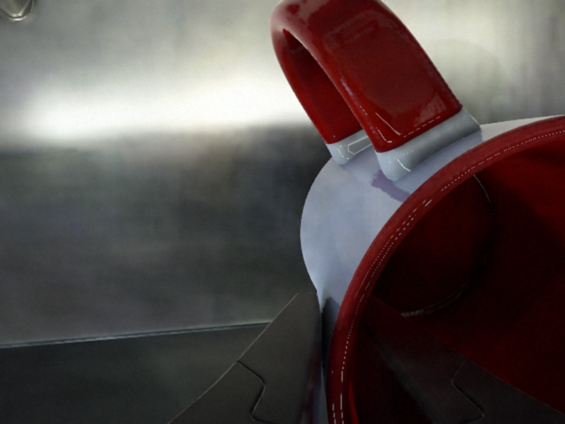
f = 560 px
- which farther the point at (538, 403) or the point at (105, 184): The point at (105, 184).
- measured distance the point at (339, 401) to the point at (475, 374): 24 mm.
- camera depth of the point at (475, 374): 72 mm.
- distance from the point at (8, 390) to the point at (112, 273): 68 mm.
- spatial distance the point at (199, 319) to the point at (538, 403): 234 mm.
